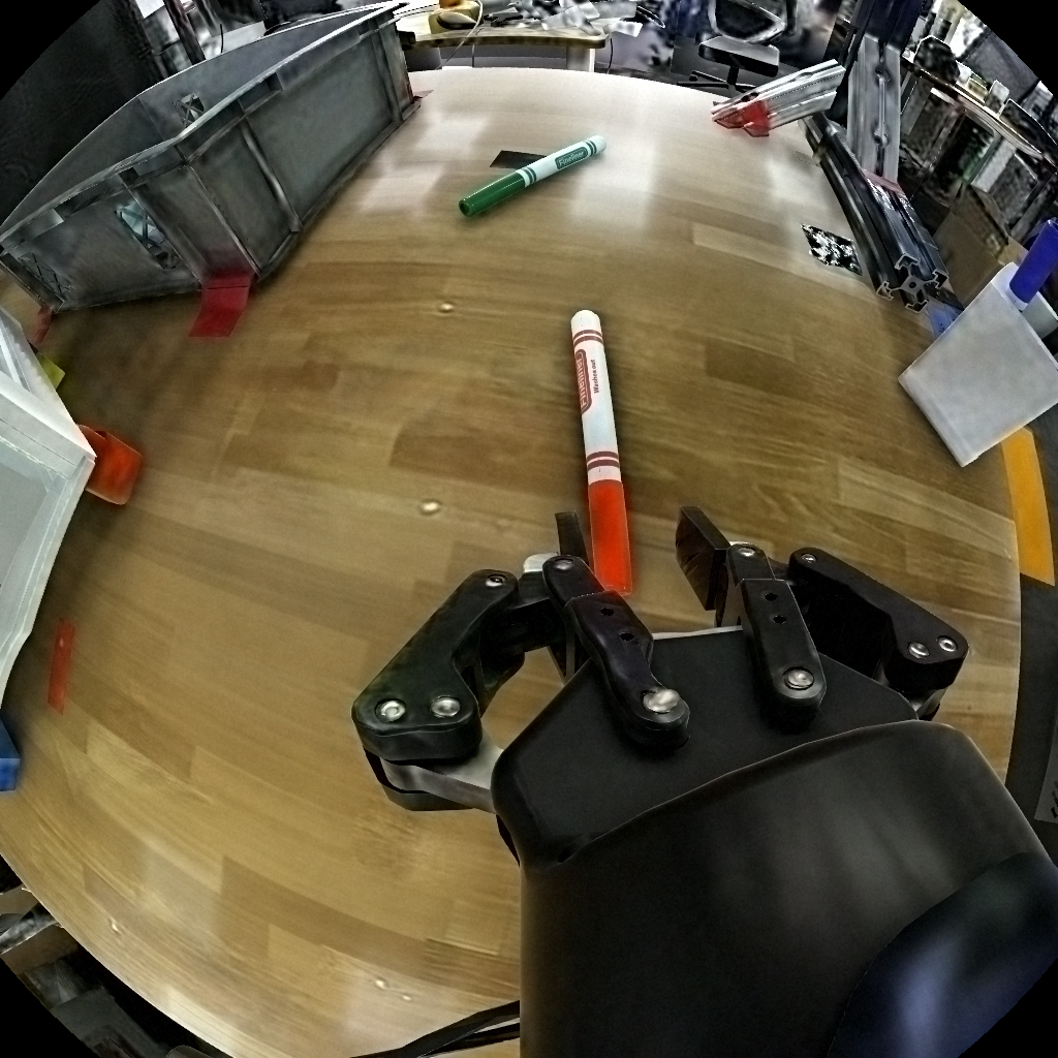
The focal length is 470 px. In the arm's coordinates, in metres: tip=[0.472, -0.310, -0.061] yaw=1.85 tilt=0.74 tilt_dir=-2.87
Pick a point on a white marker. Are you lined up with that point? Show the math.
White marker: at (556, 159)
Where the gripper would land if it went straight down: (619, 536)
Gap right in the picture ≈ -0.002 m
Gap up in the picture ≈ 0.274 m
Picture right, in the arm's axes = (cos(yaw), sin(yaw)) = (cos(1.85), sin(1.85)) = (-0.276, 0.961)
Picture up, in the arm's axes = (-sin(yaw), cos(yaw)) = (-0.961, -0.276)
Move = gap right × picture right + gap up × picture up = -0.002 × (-0.276, 0.961) + 0.274 × (-0.961, -0.276) = (-0.263, -0.078) m
Goal = tip + move = (0.472, -0.310) + (-0.263, -0.078) = (0.209, -0.388) m
Distance to move = √((-0.263)² + (-0.078)²) = 0.274 m
Lined up (within 0.02 m)? 0.274 ≥ 0.02, so no
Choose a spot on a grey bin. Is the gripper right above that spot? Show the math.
Grey bin: at (337, 93)
Where the gripper would land if it went straight down: (619, 536)
Gap right in the picture ≈ -0.162 m
Gap up in the picture ≈ 0.339 m
Picture right, in the arm's axes = (cos(yaw), sin(yaw)) = (cos(1.85), sin(1.85)) = (-0.276, 0.961)
Picture up, in the arm's axes = (-sin(yaw), cos(yaw)) = (-0.961, -0.276)
Move = gap right × picture right + gap up × picture up = -0.162 × (-0.276, 0.961) + 0.339 × (-0.961, -0.276) = (-0.281, -0.249) m
Goal = tip + move = (0.472, -0.310) + (-0.281, -0.249) = (0.191, -0.559) m
Distance to move = √((-0.281)² + (-0.249)²) = 0.375 m
Lined up (within 0.02 m)? 0.375 ≥ 0.02, so no
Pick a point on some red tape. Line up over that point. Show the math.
Red tape: at (222, 319)
Where the gripper would land if it went straight down: (619, 536)
Gap right in the picture ≈ -0.230 m
Gap up in the picture ≈ 0.165 m
Picture right, in the arm's axes = (cos(yaw), sin(yaw)) = (cos(1.85), sin(1.85)) = (-0.276, 0.961)
Picture up, in the arm's axes = (-sin(yaw), cos(yaw)) = (-0.961, -0.276)
Move = gap right × picture right + gap up × picture up = -0.230 × (-0.276, 0.961) + 0.165 × (-0.961, -0.276) = (-0.095, -0.267) m
Goal = tip + move = (0.472, -0.310) + (-0.095, -0.267) = (0.377, -0.577) m
Distance to move = √((-0.095)² + (-0.267)²) = 0.283 m
Lined up before the move (within 0.02 m)? 0.283 ≥ 0.02, so no
